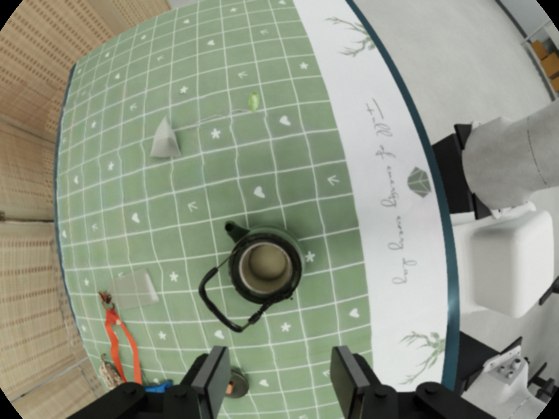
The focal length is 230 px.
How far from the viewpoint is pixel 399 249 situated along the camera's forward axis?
0.29 metres

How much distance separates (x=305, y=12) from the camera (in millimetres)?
325

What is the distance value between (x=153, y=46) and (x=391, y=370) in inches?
28.61

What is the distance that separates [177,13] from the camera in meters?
0.33

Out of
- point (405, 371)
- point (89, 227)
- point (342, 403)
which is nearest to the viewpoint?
point (342, 403)

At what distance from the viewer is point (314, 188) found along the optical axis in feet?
0.98

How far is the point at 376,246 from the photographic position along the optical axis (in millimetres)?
290

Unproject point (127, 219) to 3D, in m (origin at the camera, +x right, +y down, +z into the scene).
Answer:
(-0.235, 0.015, 0.298)

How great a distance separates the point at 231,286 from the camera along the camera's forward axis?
28.9cm

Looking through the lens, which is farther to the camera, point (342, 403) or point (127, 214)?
point (127, 214)

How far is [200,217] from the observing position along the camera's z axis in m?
0.30

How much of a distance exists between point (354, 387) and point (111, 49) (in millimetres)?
655

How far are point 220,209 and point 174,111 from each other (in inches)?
7.00

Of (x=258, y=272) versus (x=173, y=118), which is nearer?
(x=258, y=272)

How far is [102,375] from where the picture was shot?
9.69 inches

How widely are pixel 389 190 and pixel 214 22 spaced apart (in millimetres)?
440

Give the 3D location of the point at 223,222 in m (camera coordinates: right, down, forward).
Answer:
(-0.074, 0.017, 0.296)

